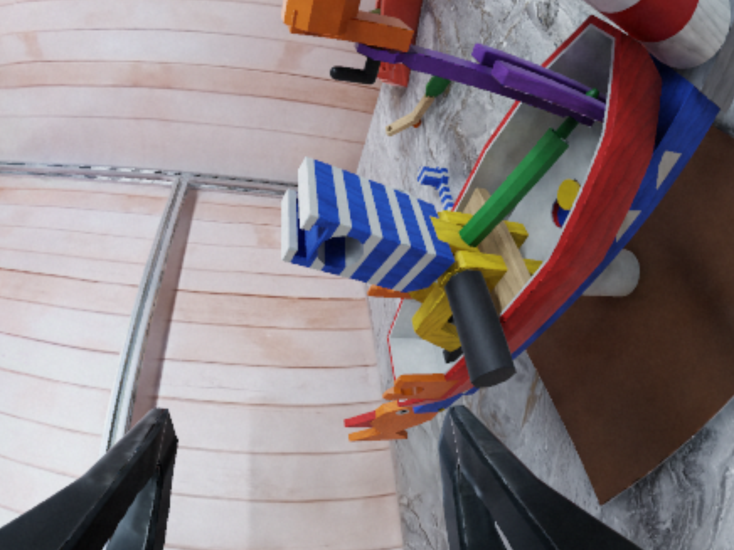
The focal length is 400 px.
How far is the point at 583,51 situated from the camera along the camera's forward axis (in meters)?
0.104

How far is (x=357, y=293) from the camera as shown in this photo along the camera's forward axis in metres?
0.727

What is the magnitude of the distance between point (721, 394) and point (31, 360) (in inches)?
29.87

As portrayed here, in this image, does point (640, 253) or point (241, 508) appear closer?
point (640, 253)

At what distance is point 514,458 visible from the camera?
0.242 feet

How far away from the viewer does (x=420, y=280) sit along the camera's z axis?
14.2 cm

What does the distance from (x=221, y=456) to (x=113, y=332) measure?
0.882 feet

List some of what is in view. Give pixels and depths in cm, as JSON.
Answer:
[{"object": "wooden stick", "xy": [435, 91], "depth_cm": 43.3}, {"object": "dark cylinder", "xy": [499, 362], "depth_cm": 11.9}]

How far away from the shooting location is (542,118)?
0.138 meters

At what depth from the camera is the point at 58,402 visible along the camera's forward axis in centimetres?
43.1

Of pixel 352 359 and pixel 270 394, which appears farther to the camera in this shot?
pixel 352 359

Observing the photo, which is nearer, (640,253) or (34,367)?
(640,253)

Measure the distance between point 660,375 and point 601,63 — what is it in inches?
5.91

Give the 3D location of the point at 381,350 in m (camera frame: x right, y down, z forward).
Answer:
(0.023, 0.113, 0.586)

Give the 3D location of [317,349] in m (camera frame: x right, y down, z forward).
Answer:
(-0.079, 0.121, 0.633)

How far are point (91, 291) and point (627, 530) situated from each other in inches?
29.74

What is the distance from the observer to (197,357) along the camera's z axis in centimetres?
56.4

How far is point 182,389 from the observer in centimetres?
52.2
